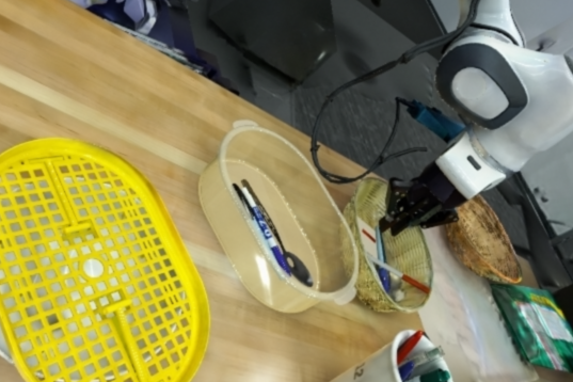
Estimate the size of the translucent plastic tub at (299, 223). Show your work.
Physical size ≈ 23.2 cm
Opposite edges: (224, 135), (323, 300)
Size in pixels = √((323 - 224)² + (300 - 135)²) = 192 px
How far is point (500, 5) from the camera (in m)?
0.63
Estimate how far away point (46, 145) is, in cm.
41.0
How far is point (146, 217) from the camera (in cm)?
44.2
